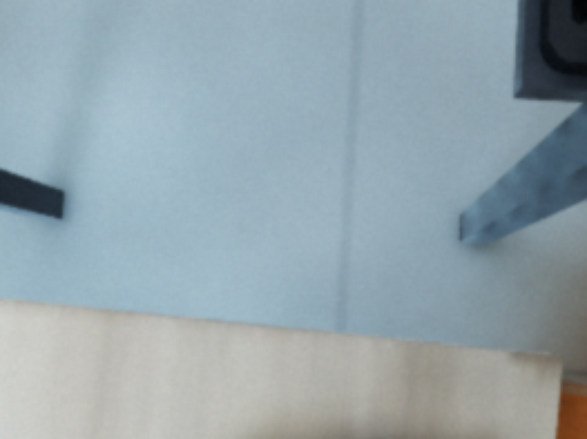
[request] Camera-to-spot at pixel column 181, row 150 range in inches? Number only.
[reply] 39.9
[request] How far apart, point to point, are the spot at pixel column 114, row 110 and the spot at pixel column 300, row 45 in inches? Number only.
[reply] 11.4
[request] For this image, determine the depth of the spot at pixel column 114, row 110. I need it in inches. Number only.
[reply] 40.7
